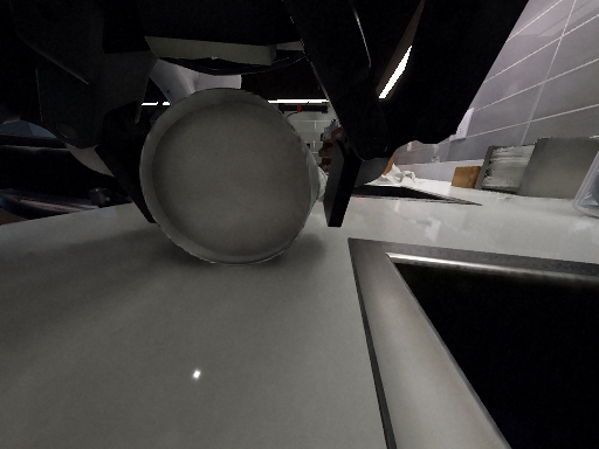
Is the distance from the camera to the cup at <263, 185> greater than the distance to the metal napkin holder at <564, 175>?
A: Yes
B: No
B: No
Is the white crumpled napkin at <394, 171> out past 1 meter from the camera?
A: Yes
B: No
B: No
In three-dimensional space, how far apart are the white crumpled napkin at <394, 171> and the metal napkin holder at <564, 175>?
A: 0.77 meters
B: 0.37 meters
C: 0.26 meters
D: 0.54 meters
B: 0.37 meters
